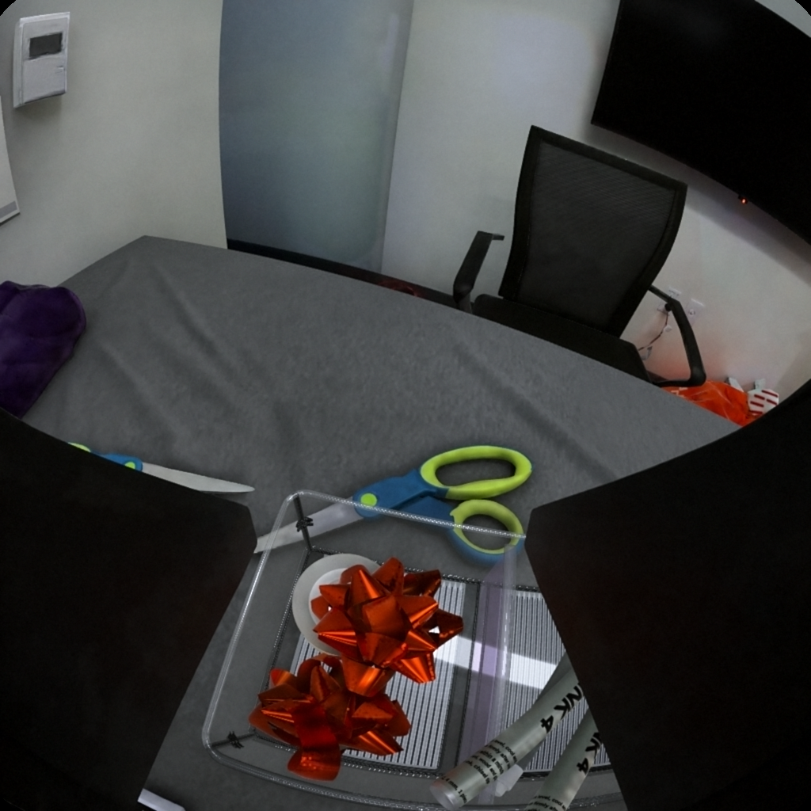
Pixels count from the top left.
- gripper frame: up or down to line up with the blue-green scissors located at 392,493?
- Down
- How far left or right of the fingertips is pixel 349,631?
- 0.018 meters to the left
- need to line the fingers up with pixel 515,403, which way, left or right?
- Right
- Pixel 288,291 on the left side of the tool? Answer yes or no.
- Yes
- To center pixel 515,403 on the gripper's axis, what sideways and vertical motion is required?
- 0.097 meters to the right, then 0.058 meters down
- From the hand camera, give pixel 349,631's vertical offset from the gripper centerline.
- 0.073 meters down
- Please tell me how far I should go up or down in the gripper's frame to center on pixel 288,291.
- 0.028 meters up
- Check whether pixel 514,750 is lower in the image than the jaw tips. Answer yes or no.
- Yes
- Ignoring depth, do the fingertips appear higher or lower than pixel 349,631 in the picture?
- Higher
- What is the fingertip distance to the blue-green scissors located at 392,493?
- 0.149 meters
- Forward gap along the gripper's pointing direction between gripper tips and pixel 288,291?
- 0.349 meters
